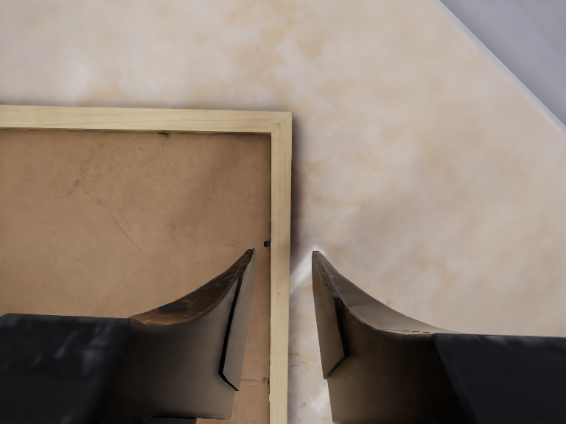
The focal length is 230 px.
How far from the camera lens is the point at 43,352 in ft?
0.101

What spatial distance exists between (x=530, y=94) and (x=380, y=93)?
14.0cm

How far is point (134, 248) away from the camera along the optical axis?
0.183 meters

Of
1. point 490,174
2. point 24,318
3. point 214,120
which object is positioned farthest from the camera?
point 490,174

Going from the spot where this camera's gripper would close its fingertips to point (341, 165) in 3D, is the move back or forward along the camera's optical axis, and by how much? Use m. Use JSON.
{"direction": "forward", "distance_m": 0.051}

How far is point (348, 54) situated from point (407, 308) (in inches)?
8.81

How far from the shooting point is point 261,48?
0.178m

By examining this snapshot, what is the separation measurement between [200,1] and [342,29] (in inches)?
4.33

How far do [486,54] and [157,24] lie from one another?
0.271m

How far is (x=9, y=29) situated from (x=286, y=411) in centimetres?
37.3

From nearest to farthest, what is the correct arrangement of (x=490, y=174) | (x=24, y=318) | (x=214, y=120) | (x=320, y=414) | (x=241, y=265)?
1. (x=24, y=318)
2. (x=241, y=265)
3. (x=214, y=120)
4. (x=490, y=174)
5. (x=320, y=414)

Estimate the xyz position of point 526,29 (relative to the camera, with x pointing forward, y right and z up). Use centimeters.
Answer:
(18.7, 20.0, 15.0)

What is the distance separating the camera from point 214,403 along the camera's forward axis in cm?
7.4

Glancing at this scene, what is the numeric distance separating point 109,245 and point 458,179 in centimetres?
29.4

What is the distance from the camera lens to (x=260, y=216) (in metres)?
0.183

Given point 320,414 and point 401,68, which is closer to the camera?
point 401,68

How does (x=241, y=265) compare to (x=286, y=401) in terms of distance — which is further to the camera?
(x=286, y=401)

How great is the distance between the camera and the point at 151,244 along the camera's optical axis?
0.600 feet

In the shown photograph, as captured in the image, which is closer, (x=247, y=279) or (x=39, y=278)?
(x=247, y=279)

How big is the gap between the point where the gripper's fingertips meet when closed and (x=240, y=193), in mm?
64

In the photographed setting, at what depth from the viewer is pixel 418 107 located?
0.614ft

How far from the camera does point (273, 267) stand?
18.2cm

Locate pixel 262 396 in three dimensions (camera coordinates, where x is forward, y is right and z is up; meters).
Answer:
(0.203, -0.018, -0.164)

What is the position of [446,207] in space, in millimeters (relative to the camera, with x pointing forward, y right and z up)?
(198, 142, 4)

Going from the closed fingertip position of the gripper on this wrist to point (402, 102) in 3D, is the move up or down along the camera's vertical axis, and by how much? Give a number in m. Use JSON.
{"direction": "up", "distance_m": 0.110}

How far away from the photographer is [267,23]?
0.176 meters

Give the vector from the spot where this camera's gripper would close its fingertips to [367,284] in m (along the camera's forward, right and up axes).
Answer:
(0.064, 0.074, -0.044)
